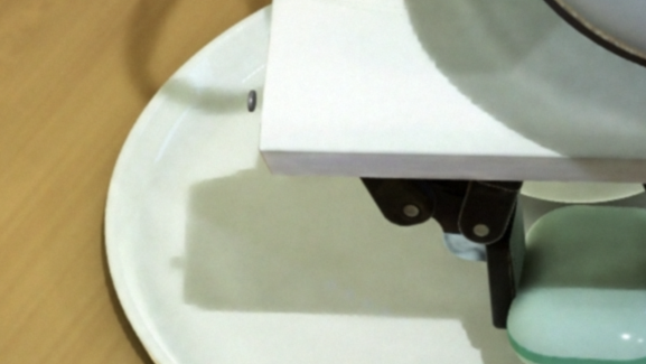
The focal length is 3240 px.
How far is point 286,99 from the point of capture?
69.4 cm

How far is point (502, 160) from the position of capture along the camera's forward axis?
68.6 cm

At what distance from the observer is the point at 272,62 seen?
69.7 centimetres

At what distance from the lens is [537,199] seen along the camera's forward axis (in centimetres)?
96.7

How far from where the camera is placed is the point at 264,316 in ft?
3.057

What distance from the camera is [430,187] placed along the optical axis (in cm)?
83.5

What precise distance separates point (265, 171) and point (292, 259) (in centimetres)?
4.3

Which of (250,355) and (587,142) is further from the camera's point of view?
(250,355)

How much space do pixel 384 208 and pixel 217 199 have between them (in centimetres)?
14.5

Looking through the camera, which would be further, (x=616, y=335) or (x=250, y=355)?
(x=250, y=355)

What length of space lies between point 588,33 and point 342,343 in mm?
342

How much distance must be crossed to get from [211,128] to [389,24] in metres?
0.310

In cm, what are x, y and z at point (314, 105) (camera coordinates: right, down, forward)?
(-0.2, -1.6, 69.3)

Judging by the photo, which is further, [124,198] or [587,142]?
[124,198]

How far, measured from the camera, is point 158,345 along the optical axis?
0.905 meters

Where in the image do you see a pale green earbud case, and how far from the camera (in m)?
(595, 262), 0.862 m

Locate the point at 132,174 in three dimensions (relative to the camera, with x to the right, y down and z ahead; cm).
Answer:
(-5.7, -0.2, 97.1)

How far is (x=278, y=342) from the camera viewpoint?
0.923 meters
